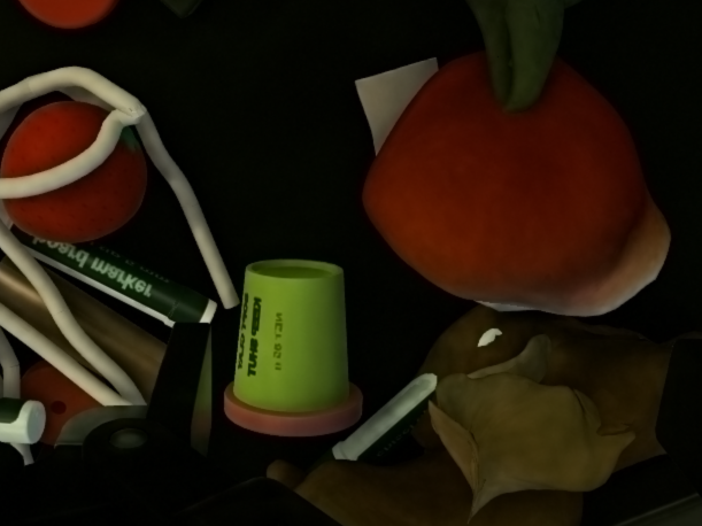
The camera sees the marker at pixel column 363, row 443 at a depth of 33.7 centimetres.
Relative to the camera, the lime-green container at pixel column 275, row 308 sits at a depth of 29.1 centimetres.
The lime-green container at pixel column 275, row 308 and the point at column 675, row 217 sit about 15.9 centimetres from each other.
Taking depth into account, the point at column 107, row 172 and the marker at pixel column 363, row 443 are 14.9 centimetres apart.
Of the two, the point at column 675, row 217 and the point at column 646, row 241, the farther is the point at column 675, row 217.
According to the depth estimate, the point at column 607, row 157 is 26.6 centimetres from the camera.
